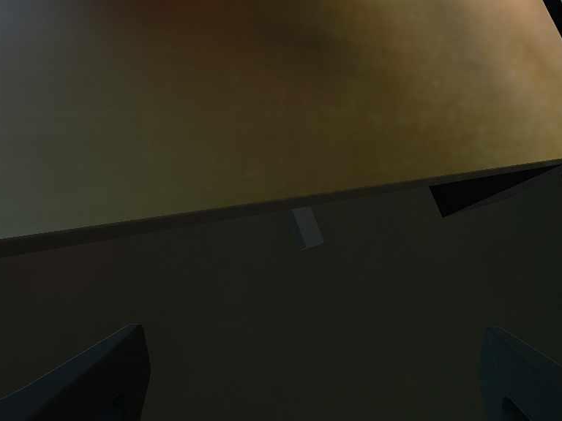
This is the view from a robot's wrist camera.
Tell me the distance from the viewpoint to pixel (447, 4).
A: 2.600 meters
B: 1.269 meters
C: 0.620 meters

C

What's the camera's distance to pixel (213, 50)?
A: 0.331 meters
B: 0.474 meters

A

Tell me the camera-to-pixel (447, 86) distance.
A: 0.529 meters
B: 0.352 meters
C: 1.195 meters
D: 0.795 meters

A

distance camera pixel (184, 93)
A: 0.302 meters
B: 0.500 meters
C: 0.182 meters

A

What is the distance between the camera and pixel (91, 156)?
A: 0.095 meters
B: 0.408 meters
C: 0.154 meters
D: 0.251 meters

D

